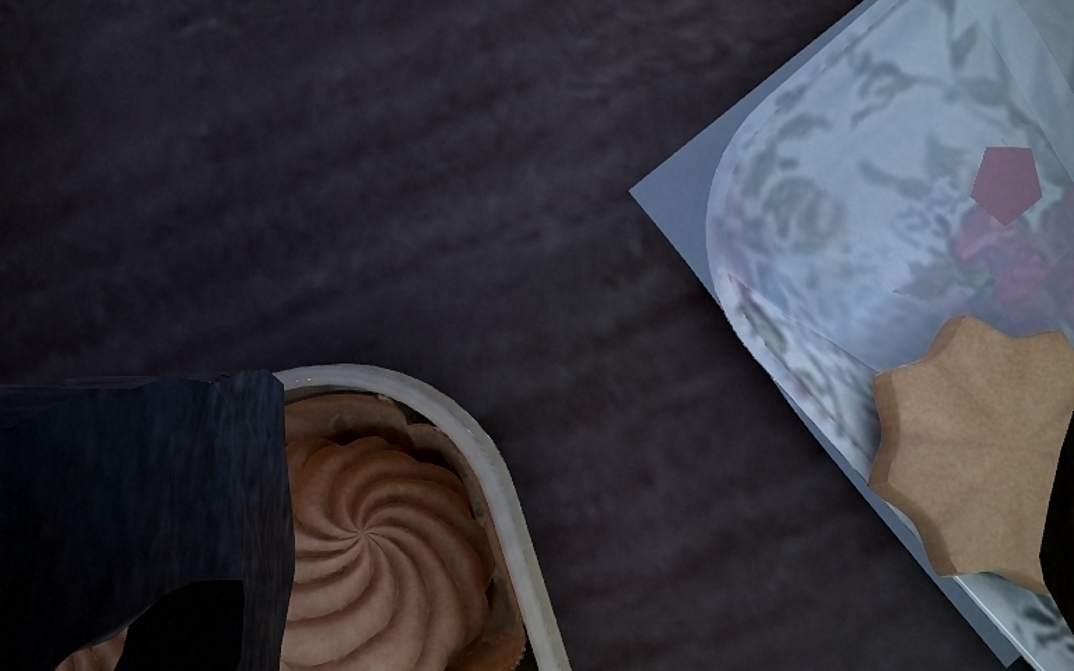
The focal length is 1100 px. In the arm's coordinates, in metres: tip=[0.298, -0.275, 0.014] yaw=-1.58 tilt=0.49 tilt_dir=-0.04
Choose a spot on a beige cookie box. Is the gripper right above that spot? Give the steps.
Beige cookie box: pixel (444, 408)
Where the gripper would land: (584, 449)
Error right in the image ≈ -0.020 m
Error up in the image ≈ 0.006 m
Image right, in the arm's axes = (cos(yaw), sin(yaw)) = (cos(-1.58), sin(-1.58)) = (-0.009, -1.000)
Image up, in the arm's axes = (-sin(yaw), cos(yaw)) = (1.000, -0.009)
Move = error right × image right + error up × image up = -0.020 × (-0.009, -1.000) + 0.006 × (1.000, -0.009) = (0.006, 0.020) m
Target = tip + move = (0.298, -0.275) + (0.006, 0.020) = (0.304, -0.255) m
Distance to move = √(0.006² + 0.020²) = 0.021 m
Lined up (within 0.02 m)? 0.021 ≥ 0.02, so no
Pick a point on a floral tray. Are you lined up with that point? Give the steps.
Floral tray: pixel (829, 401)
Where the gripper would land: (584, 449)
Error right in the image ≈ 0.039 m
Error up in the image ≈ 0.008 m
Image right, in the arm's axes = (cos(yaw), sin(yaw)) = (cos(-1.58), sin(-1.58)) = (-0.009, -1.000)
Image up, in the arm's axes = (-sin(yaw), cos(yaw)) = (1.000, -0.009)
Move = error right × image right + error up × image up = 0.039 × (-0.009, -1.000) + 0.008 × (1.000, -0.009) = (0.008, -0.039) m
Target = tip + move = (0.298, -0.275) + (0.008, -0.039) = (0.306, -0.314) m
Distance to move = √(0.008² + (-0.039)²) = 0.040 m
Lined up (within 0.02 m)? 0.040 ≥ 0.02, so no
